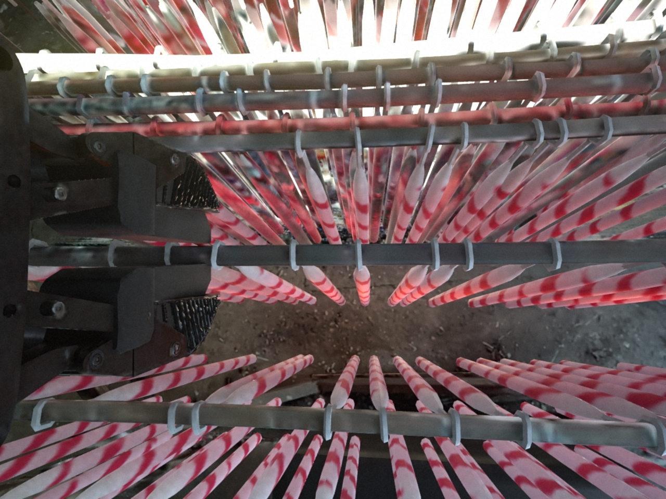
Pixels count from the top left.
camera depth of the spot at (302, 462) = 36.9 cm
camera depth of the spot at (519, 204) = 28.2 cm
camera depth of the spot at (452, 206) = 36.3 cm
